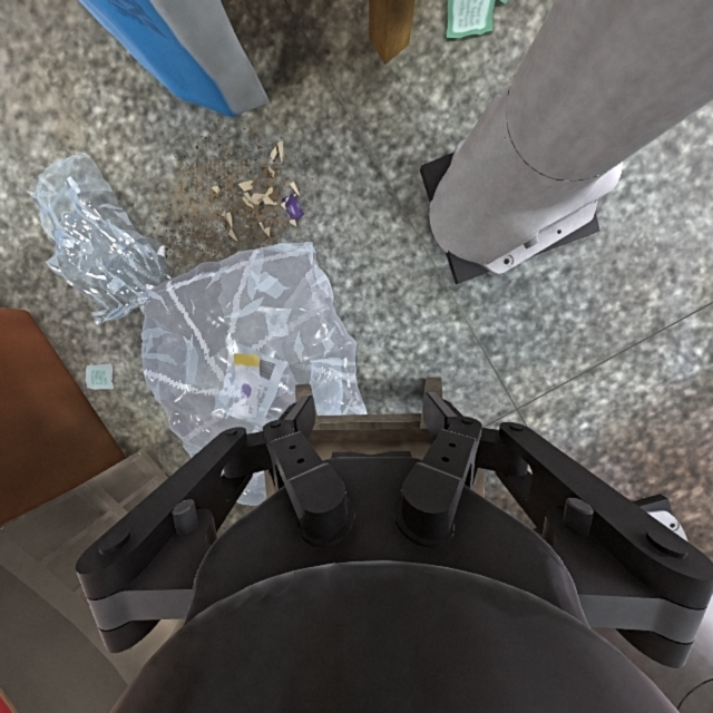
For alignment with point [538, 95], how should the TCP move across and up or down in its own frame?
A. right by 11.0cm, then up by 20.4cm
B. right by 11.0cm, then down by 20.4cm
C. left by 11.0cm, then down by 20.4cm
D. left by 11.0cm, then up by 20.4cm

A

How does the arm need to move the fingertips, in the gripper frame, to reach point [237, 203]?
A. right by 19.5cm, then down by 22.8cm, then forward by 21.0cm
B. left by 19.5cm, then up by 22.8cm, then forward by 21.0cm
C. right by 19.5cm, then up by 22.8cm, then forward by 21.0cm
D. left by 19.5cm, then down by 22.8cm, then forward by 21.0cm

B

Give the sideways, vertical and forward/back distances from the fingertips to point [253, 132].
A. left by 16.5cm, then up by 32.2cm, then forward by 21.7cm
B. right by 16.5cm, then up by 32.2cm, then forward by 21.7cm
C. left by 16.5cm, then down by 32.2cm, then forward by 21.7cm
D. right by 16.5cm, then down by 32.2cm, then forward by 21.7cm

A

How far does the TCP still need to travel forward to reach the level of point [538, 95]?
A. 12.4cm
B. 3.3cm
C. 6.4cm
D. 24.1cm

B

